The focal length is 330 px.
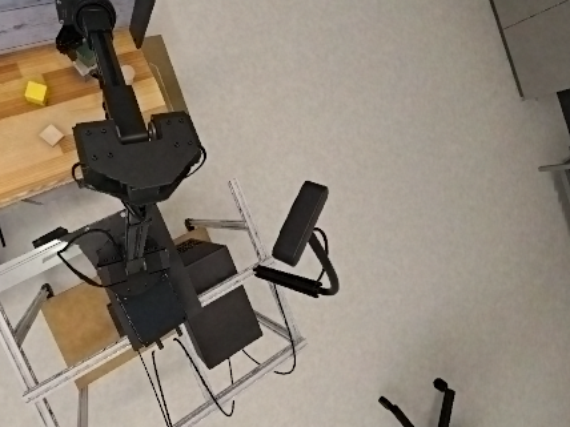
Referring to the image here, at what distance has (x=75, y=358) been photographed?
2.770 ft

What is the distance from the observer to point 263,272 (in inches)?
27.22

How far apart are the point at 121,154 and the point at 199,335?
619 mm

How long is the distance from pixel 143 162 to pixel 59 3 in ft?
0.740

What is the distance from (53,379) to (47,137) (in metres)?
0.430

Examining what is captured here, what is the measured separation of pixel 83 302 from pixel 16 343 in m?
0.384

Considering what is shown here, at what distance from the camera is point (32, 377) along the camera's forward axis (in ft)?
1.663

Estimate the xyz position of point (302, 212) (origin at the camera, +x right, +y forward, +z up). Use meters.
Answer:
(0.010, 0.342, 0.003)

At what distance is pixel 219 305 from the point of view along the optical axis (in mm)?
780

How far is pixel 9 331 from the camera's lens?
19.06 inches

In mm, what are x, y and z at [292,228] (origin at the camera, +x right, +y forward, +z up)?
(0, 339, -13)

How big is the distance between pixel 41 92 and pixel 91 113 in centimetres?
9.0

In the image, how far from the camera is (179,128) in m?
0.268

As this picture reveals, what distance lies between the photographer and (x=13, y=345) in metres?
0.488

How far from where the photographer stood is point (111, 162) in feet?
0.747

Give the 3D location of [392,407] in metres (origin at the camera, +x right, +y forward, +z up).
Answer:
(0.428, 1.678, -0.861)

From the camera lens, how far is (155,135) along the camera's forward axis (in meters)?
0.266

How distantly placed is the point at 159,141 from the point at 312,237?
0.659ft
